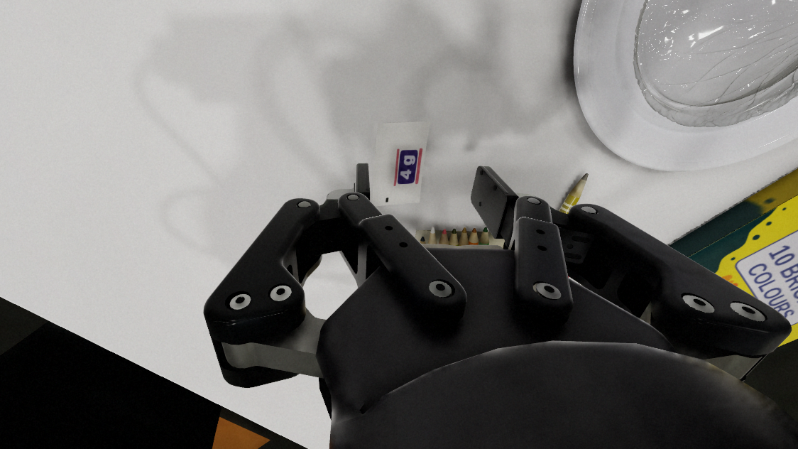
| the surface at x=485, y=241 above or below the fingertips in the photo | below |
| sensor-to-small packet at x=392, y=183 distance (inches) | 8.3 |
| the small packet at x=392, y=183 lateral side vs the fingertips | left |
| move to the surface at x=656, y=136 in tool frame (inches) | 6.0 to the right; 0.6 up; 1.3 forward |
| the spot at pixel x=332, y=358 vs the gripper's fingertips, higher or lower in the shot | lower |
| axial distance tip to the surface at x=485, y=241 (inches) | 1.2 |
